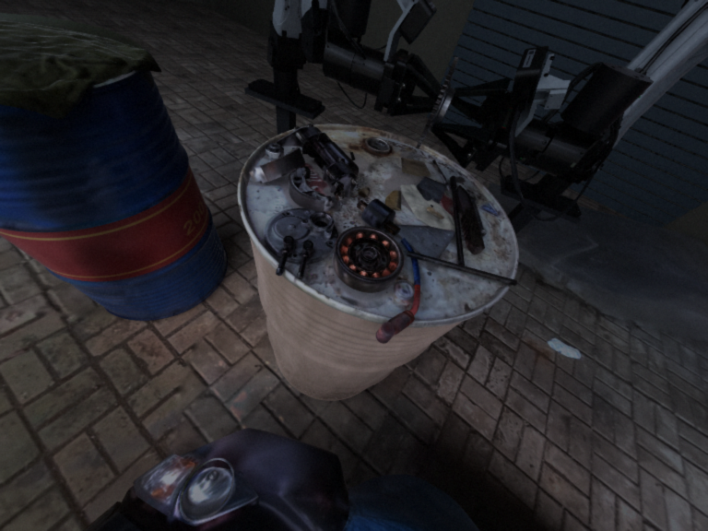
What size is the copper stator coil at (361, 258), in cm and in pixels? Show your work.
Real span ≈ 10.5 cm
Opposite edges: (333, 251), (402, 268)
Span in pixels = sqrt((402 - 333)^2 + (268 - 251)^2) = 71 px
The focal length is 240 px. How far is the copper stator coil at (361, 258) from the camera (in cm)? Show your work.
Distance = focal length * real span / span in pixels = 240 * 10.5 / 71 = 35.5 cm
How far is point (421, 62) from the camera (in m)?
0.387
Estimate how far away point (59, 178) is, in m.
0.557
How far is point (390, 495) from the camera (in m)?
0.550
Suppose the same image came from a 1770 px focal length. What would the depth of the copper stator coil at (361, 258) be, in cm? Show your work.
Distance = focal length * real span / span in pixels = 1770 * 10.5 / 71 = 261.8 cm
